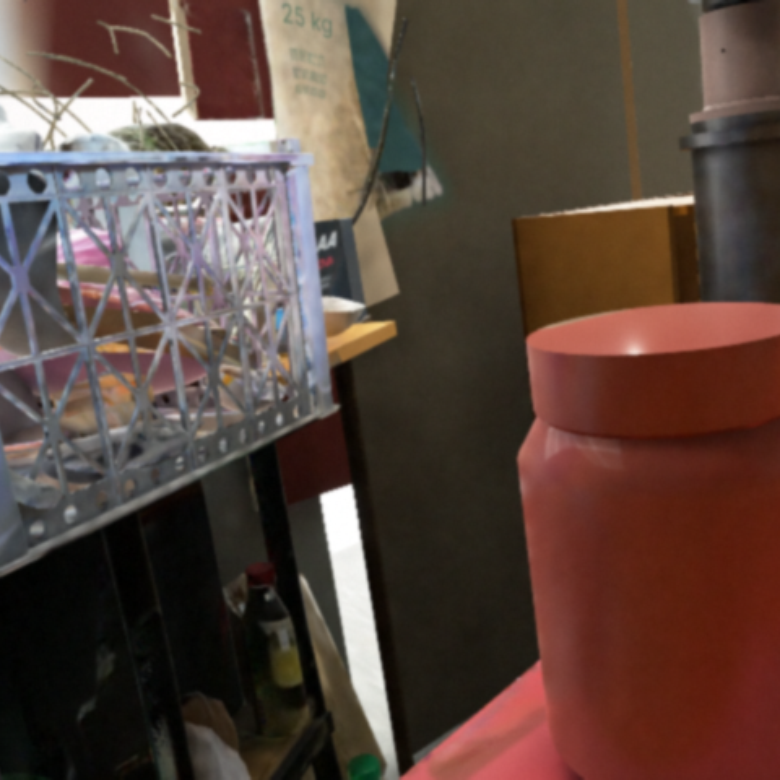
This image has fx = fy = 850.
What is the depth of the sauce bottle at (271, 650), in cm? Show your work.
True size ≈ 19.3 cm
Opposite edges: (258, 562), (284, 737)
Size in the image = √((284 − 258)² + (737 − 562)²) = 177 px
Depth = focal length × true size / size in the image = 850 × 19.3 / 177 = 92.7 cm
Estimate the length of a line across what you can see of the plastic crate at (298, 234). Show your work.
True size ≈ 20.7 cm
Opposite edges: (146, 151), (163, 497)
Size in the image = √((163 − 146)² + (497 − 151)²) = 346 px
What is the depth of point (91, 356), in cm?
47.3
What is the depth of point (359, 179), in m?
1.462
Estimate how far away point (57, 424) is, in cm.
45.6
